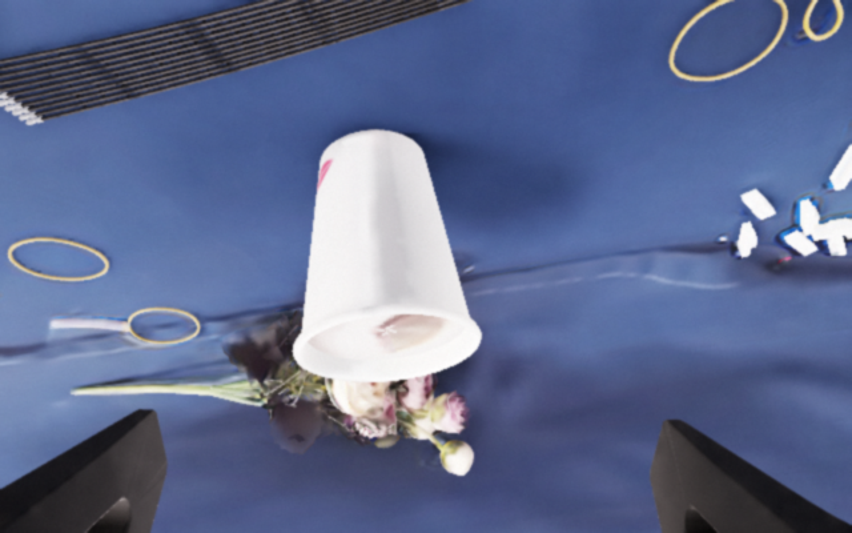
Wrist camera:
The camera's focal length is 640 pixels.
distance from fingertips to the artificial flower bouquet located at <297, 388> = 27 cm.
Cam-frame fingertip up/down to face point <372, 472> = Down.
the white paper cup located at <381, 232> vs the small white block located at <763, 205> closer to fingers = The white paper cup.
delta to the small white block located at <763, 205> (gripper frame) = Right 19 cm, then down 6 cm, then forward 23 cm.
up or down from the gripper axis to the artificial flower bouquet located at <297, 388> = Down.
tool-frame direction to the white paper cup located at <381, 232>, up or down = Down.
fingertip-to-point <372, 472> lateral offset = Left 4 cm.
